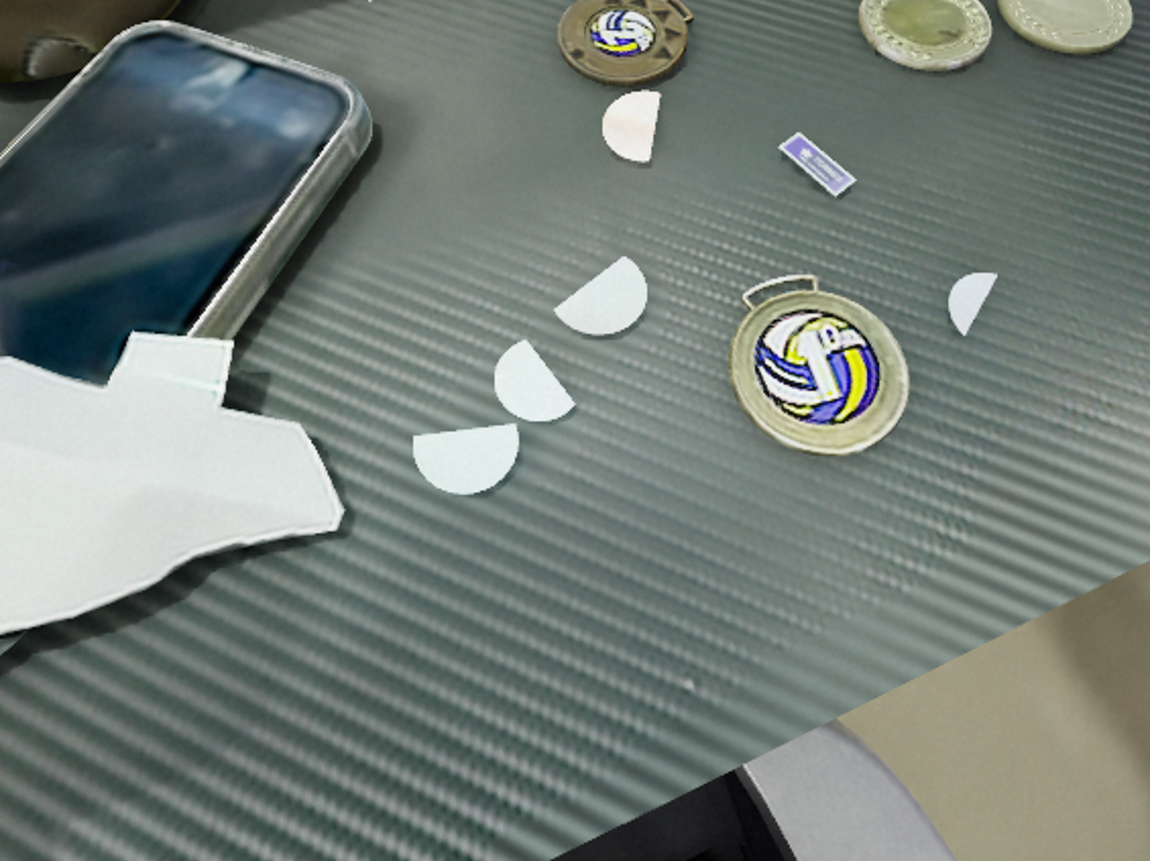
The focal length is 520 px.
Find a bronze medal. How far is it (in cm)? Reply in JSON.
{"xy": [629, 25], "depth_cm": 15.1}
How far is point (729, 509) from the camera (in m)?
0.11
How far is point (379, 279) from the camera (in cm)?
12.6
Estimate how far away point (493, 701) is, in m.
0.10
